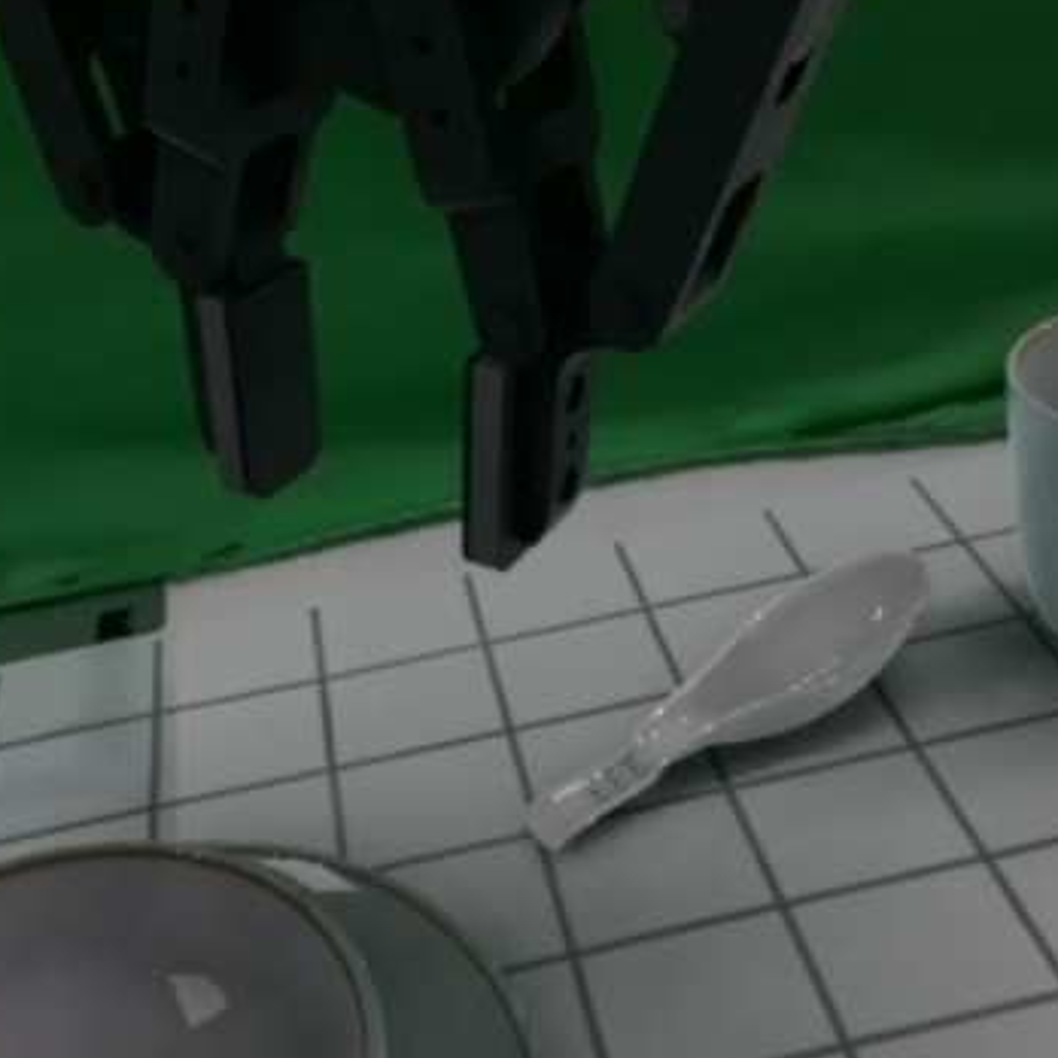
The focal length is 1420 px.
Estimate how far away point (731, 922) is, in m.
0.314
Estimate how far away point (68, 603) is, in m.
0.442
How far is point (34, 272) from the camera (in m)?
0.424
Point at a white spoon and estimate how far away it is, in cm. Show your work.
Location: (837, 606)
Opposite edges: (545, 847), (923, 564)
Span in the image = √((923 - 545)² + (847 - 564)²) = 472 px
Actual span ≈ 12.2 cm
Depth = focal length · actual span / span in the image = 1420 · 12.2 / 472 = 36.7 cm
